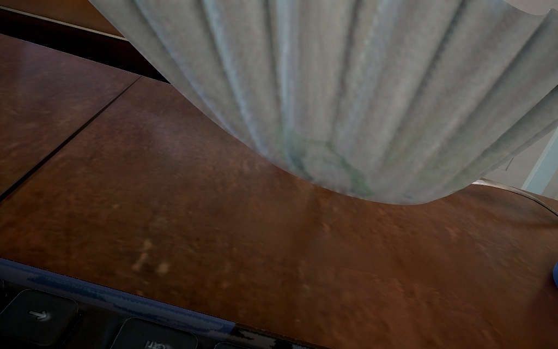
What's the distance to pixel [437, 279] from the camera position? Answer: 22 centimeters
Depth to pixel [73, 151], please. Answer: 22 centimeters
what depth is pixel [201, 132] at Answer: 29 centimeters
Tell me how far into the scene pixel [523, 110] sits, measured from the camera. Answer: 10 centimeters
